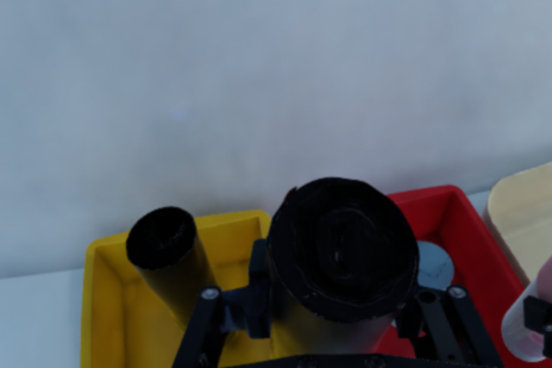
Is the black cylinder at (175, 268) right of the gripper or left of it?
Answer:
left
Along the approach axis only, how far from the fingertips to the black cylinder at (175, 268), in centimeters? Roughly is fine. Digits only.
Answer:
6
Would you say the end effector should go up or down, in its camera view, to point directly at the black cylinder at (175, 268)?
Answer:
down
